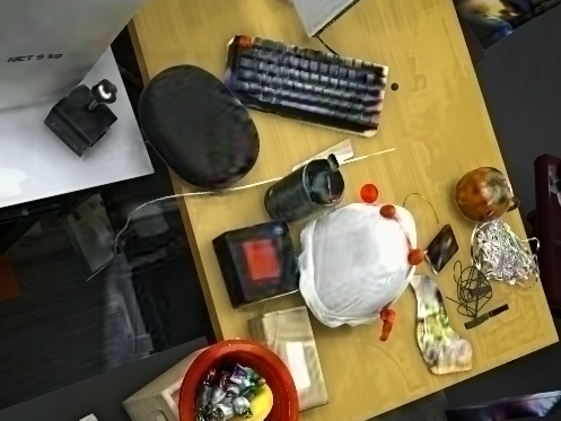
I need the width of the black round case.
About 0.20 m
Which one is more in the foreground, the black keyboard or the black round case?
The black round case
